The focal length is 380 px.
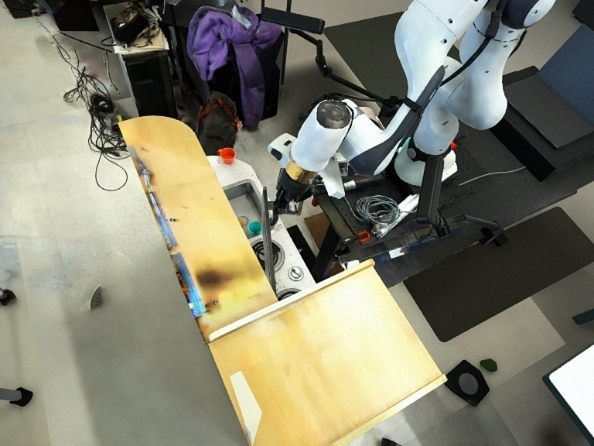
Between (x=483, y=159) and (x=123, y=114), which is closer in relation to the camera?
(x=483, y=159)

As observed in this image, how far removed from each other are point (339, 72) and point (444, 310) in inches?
67.83

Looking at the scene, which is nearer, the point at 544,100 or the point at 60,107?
the point at 544,100

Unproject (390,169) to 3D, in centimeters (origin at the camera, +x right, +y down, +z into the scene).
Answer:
(33.4, -19.3, 137.6)

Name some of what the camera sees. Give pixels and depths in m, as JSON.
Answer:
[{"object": "coiled grey cable", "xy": [386, 203], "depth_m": 1.261}, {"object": "purple cloth", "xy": [209, 37], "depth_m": 1.830}, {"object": "microwave door", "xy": [270, 270], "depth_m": 0.862}, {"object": "grey furniture leg", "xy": [23, 398], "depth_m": 1.473}]

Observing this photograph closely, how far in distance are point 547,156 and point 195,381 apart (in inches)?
64.39

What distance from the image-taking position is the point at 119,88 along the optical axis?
2.377m

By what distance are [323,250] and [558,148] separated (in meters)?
0.958

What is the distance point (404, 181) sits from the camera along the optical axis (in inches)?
50.82

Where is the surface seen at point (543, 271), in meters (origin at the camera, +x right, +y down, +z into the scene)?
(1.320, 0.259, 2.054)

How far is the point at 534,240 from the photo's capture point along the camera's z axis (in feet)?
7.043

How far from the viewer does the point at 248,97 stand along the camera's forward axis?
2.097 metres

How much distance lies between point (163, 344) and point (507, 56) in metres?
1.614

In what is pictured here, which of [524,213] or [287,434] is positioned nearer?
[287,434]

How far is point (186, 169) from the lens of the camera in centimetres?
95.2

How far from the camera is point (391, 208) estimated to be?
1251 mm

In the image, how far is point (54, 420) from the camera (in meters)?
1.496

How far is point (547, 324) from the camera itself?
6.266 ft
